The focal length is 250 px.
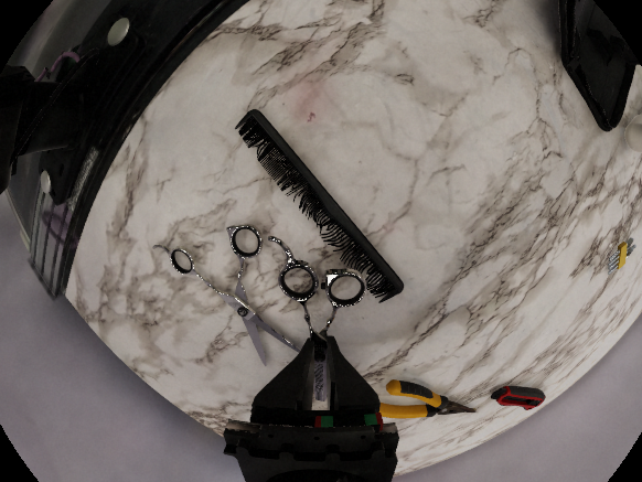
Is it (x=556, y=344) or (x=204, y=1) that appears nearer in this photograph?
(x=204, y=1)

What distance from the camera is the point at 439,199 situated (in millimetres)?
167

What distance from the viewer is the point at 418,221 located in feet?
0.570

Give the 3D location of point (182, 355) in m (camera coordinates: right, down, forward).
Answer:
(-0.163, 0.133, 0.244)

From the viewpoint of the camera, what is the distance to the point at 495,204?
0.164 metres

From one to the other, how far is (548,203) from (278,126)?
23.3 centimetres

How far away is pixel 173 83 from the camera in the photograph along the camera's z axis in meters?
0.145

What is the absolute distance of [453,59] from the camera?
129 millimetres

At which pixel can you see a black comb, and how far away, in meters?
(366, 248), 0.179 meters

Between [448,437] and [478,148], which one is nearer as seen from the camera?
[478,148]

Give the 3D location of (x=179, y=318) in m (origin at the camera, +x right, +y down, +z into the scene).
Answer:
(-0.145, 0.078, 0.222)

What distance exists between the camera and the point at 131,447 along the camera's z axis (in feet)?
0.696

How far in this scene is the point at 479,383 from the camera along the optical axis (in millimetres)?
237

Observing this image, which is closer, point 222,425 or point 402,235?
point 402,235

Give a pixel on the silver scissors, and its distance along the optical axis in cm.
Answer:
(320, 353), 17.4 cm

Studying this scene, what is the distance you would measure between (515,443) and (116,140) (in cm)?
75.8

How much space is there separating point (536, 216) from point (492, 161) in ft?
0.232

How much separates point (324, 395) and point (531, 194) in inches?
9.98

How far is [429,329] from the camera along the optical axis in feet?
0.680
